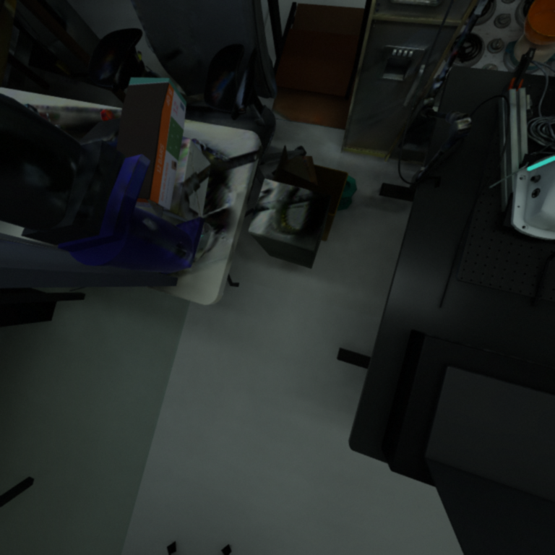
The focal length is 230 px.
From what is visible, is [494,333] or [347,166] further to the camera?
[347,166]

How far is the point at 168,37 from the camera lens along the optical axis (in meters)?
0.890

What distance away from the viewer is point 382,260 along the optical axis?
1398mm

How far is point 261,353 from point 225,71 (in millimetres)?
1385

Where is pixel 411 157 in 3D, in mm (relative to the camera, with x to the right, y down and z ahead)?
(780, -700, 1339)

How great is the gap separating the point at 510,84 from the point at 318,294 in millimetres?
1105

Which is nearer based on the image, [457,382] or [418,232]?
[457,382]

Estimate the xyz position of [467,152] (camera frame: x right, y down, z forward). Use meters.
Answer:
(0.569, -0.374, 0.690)

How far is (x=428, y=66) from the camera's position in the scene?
0.835 m

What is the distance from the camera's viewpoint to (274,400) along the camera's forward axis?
4.766 feet

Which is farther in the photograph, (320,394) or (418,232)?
(320,394)

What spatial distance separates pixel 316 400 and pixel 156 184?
140.6 cm

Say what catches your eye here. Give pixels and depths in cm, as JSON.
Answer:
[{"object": "carton", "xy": [191, 178], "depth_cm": 69.4}]

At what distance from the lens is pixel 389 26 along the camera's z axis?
0.749 m

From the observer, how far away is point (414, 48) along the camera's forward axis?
2.592ft

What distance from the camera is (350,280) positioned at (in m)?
1.421

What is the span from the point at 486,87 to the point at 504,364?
79.9cm

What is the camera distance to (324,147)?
1486mm
